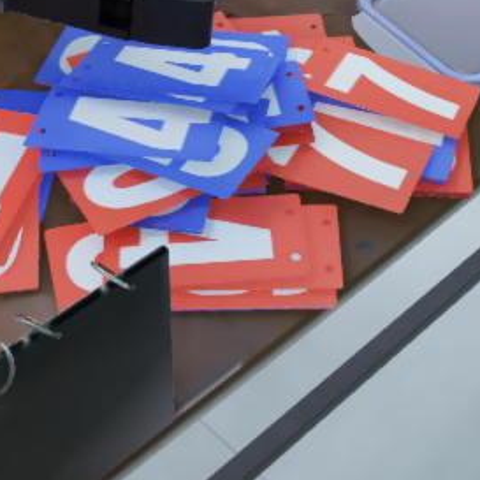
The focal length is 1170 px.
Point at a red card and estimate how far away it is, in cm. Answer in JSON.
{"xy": [458, 97], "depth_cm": 94.4}
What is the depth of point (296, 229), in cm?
83.2
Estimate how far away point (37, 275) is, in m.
0.79
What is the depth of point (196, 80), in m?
0.90
